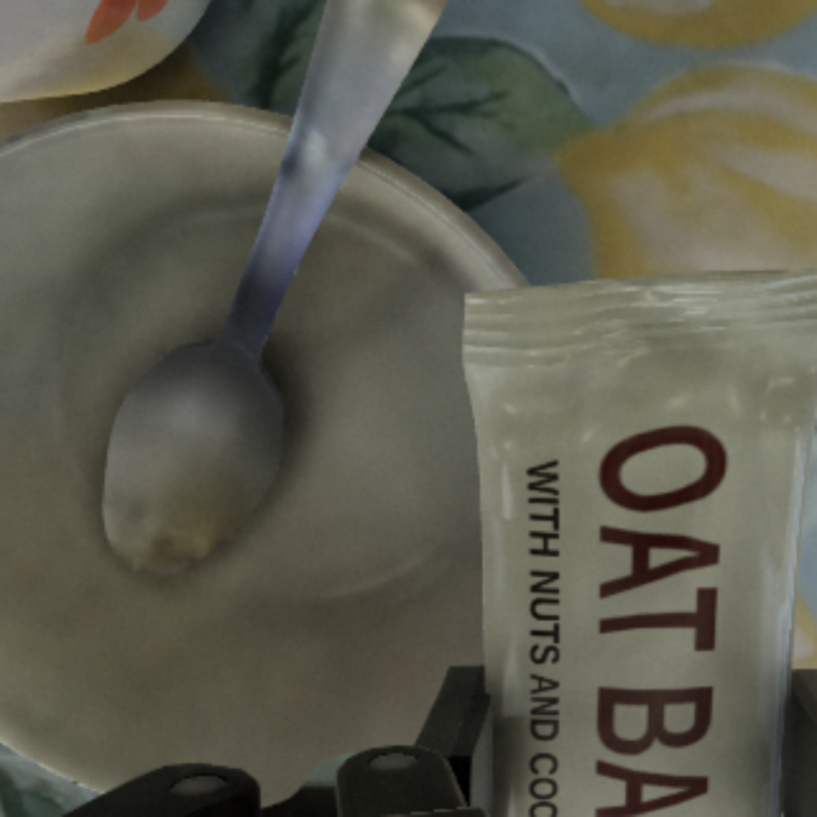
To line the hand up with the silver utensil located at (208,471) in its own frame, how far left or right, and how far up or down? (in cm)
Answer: Left: 9.5 cm, up: 2.7 cm
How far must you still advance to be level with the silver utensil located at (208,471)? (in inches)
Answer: About 4.2 in
